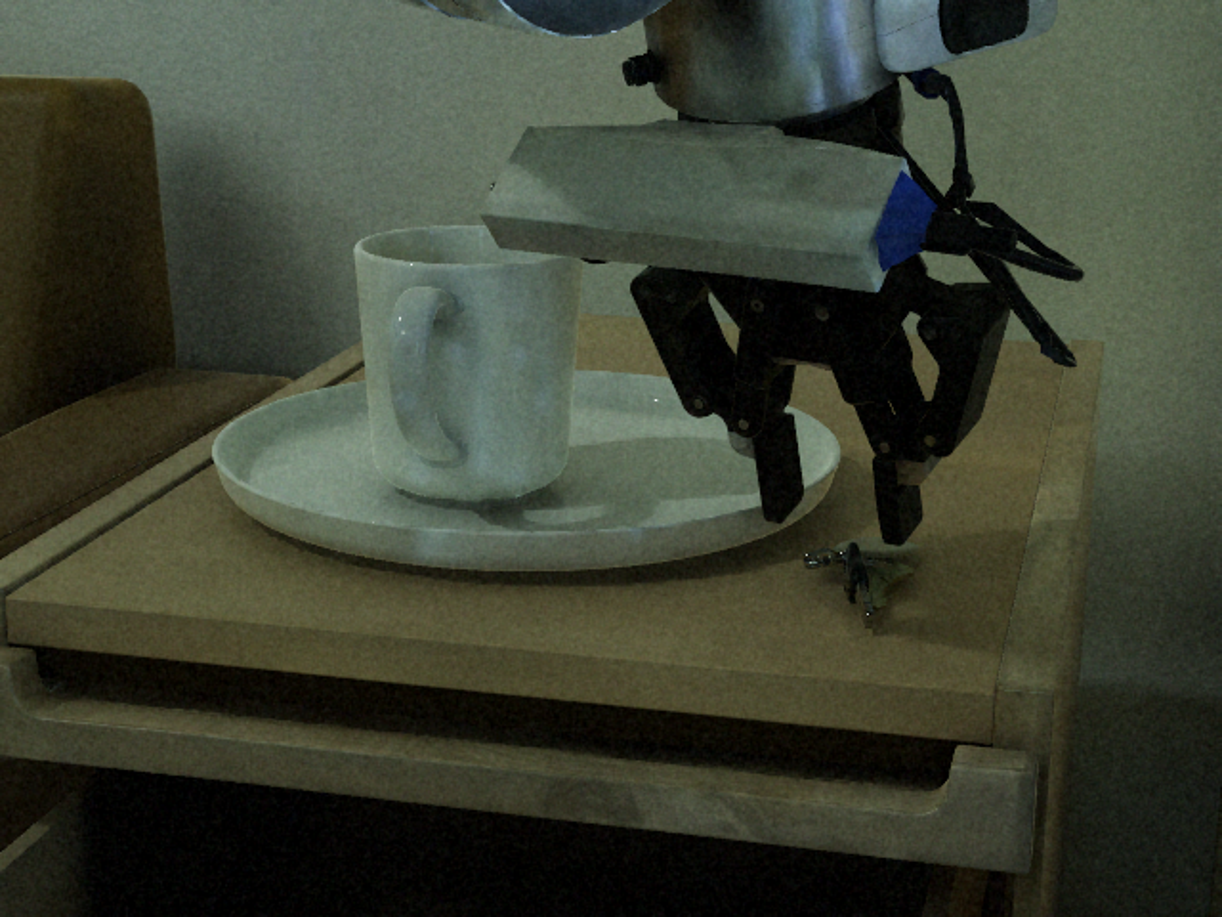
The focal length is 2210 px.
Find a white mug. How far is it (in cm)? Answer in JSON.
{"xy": [438, 325], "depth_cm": 85.8}
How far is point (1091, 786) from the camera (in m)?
1.49
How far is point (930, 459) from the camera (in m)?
0.78
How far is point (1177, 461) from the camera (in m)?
1.42
